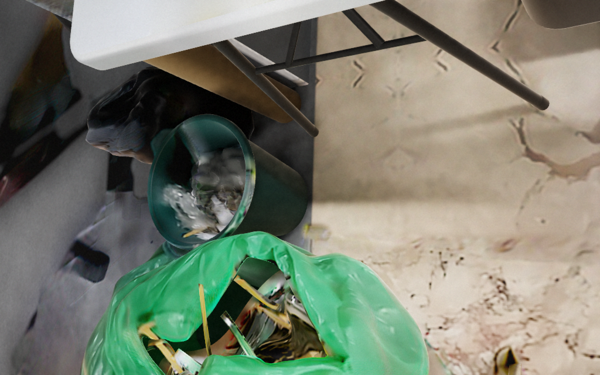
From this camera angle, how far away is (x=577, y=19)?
1.07 metres

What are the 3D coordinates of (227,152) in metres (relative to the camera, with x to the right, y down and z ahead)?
(-0.174, -0.085, 1.353)

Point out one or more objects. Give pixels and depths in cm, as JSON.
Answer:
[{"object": "green trash bin", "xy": [210, 181], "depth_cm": 136.0}]

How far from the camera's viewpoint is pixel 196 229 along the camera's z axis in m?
1.37

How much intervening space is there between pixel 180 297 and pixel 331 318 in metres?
0.34

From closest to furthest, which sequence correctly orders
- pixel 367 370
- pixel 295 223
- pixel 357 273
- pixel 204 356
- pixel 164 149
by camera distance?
pixel 367 370, pixel 357 273, pixel 204 356, pixel 164 149, pixel 295 223

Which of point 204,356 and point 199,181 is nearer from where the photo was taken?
point 204,356

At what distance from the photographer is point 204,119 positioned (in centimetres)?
128.3

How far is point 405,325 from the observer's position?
1.05m

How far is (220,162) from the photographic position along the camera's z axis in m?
1.36

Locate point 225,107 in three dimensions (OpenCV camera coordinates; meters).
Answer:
(-0.192, -0.205, 1.456)

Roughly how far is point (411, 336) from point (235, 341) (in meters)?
0.39

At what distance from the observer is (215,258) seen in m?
1.10

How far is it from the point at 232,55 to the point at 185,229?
48.9cm

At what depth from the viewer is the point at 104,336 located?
4.209ft

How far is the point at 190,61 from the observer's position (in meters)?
1.20

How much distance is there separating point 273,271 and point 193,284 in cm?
32.7

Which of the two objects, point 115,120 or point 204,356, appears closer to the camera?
point 204,356
